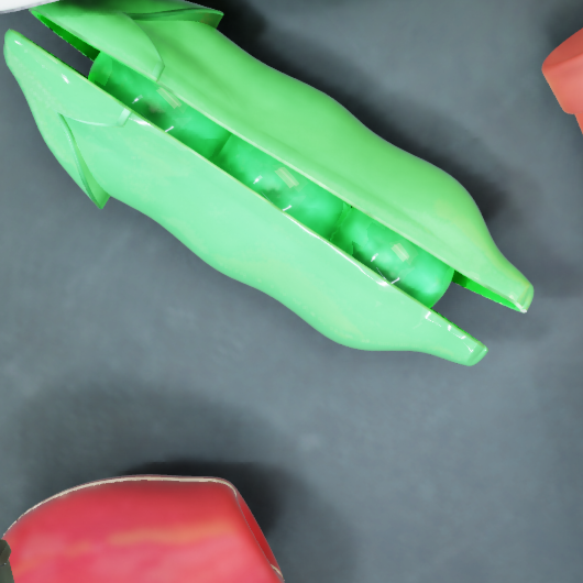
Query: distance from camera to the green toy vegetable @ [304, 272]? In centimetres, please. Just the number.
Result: 15.4
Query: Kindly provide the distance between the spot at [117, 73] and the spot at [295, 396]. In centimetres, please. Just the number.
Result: 7.5
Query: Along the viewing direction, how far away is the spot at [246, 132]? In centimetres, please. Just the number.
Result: 14.7
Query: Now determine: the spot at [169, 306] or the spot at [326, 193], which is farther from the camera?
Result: spot at [169, 306]
